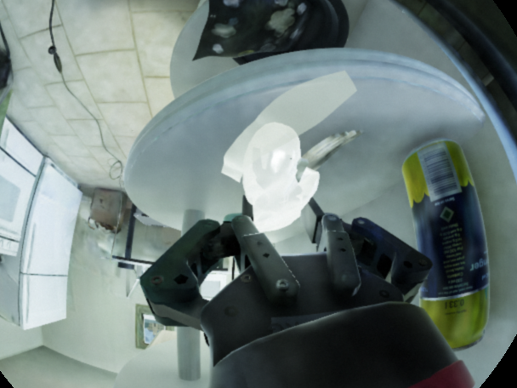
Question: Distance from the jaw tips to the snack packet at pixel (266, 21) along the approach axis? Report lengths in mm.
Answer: 113

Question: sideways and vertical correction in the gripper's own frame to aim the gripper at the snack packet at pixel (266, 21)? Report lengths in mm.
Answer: right: 1 / up: 194

